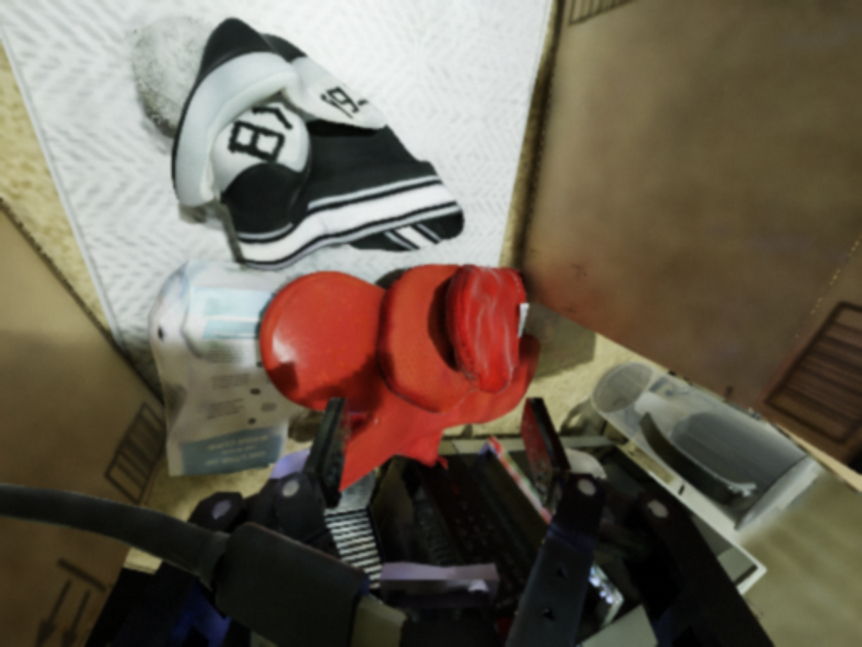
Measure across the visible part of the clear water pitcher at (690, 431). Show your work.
Actual span ≈ 14.1 cm
Opposite edges: (661, 466), (718, 400)
Span in pixels = √((718 − 661)² + (466 − 400)²) = 87 px
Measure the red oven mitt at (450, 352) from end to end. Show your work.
Actual span ≈ 14.2 cm
Opposite edges: (447, 412), (455, 264)
Span in pixels = √((455 − 447)² + (412 − 264)²) = 148 px
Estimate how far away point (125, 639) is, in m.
0.07
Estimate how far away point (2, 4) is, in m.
0.17
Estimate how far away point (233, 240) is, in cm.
26.0
